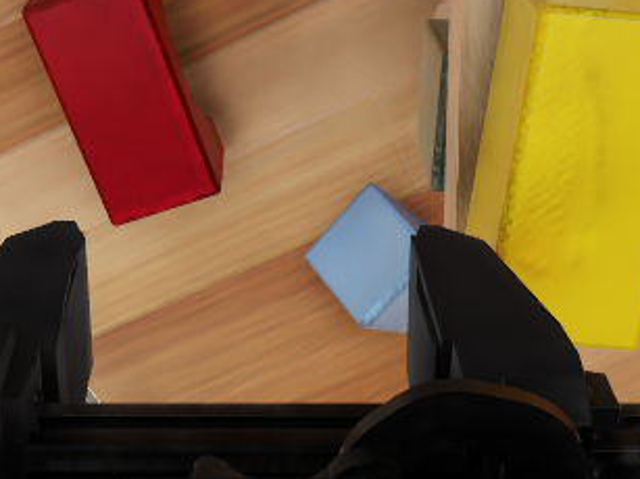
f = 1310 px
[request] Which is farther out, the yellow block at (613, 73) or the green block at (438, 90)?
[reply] green block
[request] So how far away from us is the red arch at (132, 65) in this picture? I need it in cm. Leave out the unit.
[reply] 31.2
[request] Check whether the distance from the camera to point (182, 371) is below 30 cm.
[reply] no
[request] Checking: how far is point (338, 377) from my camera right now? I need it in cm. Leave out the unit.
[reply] 38.7
